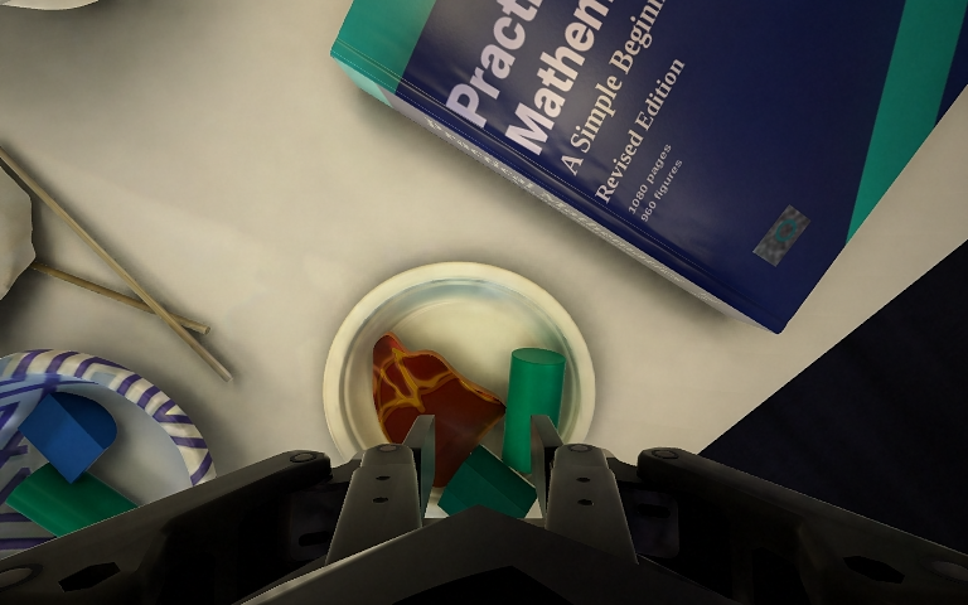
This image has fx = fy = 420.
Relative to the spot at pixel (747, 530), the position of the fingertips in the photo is higher.
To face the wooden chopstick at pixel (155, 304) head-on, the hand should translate 17.7 cm left and 5.1 cm up.
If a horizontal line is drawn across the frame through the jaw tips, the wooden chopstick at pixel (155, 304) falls above it.
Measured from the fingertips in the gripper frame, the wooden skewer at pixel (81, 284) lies 21.7 cm left, 6.2 cm up and 7.8 cm forward.
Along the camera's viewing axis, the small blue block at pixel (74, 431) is 22.5 cm out.
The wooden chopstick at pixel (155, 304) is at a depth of 22.6 cm.
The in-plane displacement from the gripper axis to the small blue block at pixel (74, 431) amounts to 21.9 cm left and 1.7 cm down.
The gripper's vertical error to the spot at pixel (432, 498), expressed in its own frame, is 6.1 cm down.
